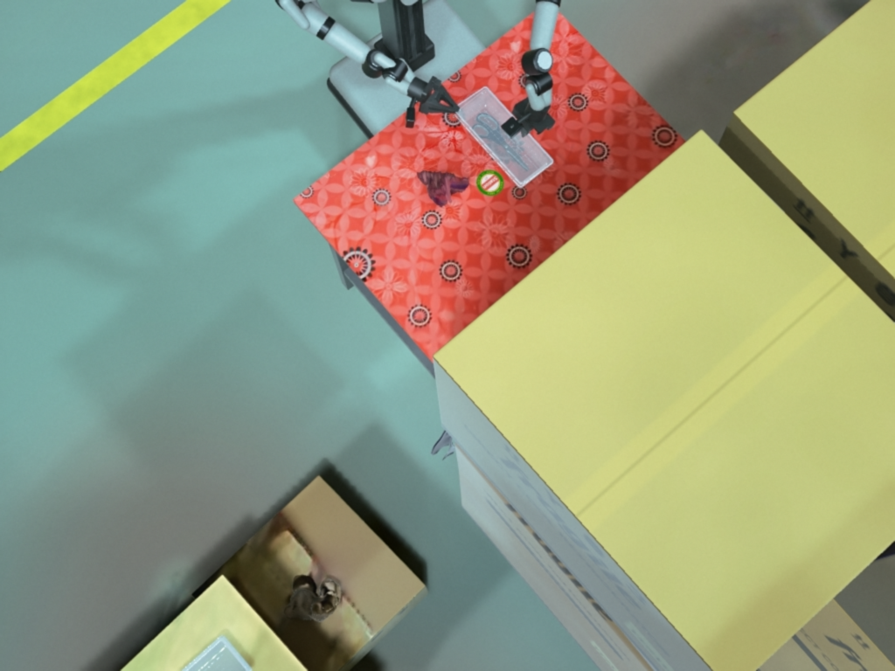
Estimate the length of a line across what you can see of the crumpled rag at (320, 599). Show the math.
Actual size: about 14.0 cm
Opposite edges: (291, 596), (338, 602)
Apparent size = sqrt((338 - 291)^2 + (602 - 596)^2) = 47 px
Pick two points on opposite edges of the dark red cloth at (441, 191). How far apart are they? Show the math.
Actual size: about 9.1 cm
Opposite edges: (441, 206), (443, 173)
Apparent size = sqrt((443 - 441)^2 + (206 - 173)^2) = 33 px
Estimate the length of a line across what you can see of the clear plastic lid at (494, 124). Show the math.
Actual size: about 28.7 cm
Opposite edges: (469, 96), (538, 173)
Apparent size = sqrt((538 - 469)^2 + (173 - 96)^2) = 103 px
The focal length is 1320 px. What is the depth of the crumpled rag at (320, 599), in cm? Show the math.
Depth = focal length * actual size / apparent size = 1320 * 14.0 / 47 = 393.2 cm
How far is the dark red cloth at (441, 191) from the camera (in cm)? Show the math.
Depth = focal length * actual size / apparent size = 1320 * 9.1 / 33 = 364.0 cm
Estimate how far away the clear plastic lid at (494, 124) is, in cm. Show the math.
Depth = focal length * actual size / apparent size = 1320 * 28.7 / 103 = 367.8 cm
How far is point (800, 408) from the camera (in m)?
2.107
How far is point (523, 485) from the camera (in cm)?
231.9
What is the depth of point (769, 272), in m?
2.166
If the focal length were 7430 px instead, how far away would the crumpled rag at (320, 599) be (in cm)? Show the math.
Depth = focal length * actual size / apparent size = 7430 * 14.0 / 47 = 2213.2 cm
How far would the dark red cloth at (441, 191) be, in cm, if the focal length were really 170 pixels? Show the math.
Depth = focal length * actual size / apparent size = 170 * 9.1 / 33 = 46.9 cm
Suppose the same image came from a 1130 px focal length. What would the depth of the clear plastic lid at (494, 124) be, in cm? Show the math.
Depth = focal length * actual size / apparent size = 1130 * 28.7 / 103 = 314.9 cm
